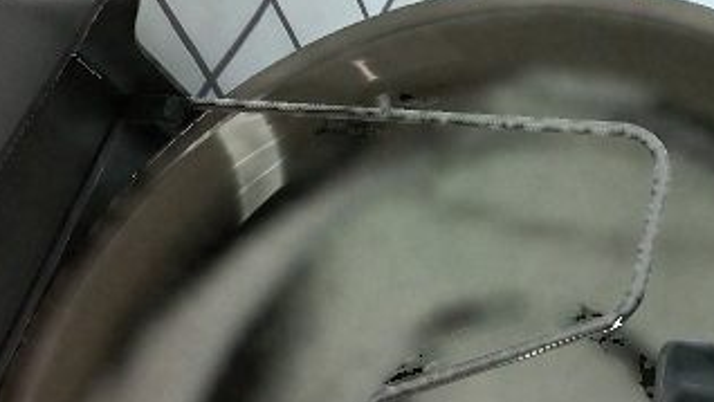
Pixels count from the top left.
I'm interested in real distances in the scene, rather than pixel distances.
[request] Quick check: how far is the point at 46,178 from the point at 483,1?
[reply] Looks like 4.5 in.
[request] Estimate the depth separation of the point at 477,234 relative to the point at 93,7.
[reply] 1.7 in farther.
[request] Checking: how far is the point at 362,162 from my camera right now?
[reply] About 10.7 in.
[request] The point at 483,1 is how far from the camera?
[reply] Close to 9.6 in.
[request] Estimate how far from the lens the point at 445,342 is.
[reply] The depth is 10.0 in.
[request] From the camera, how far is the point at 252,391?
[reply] I'd say 10.3 in.
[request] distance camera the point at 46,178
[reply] Around 10.0 in.
